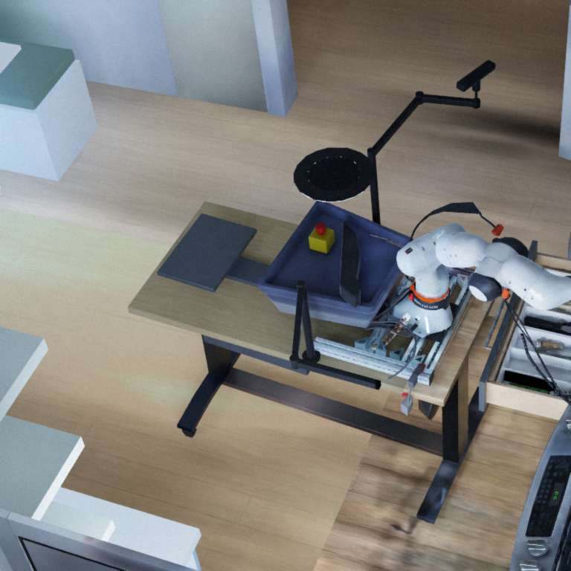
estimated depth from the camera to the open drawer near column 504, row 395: 4.11 meters.
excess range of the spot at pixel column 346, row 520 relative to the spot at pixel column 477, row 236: 0.94 meters.
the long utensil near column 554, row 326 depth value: 4.29 meters.
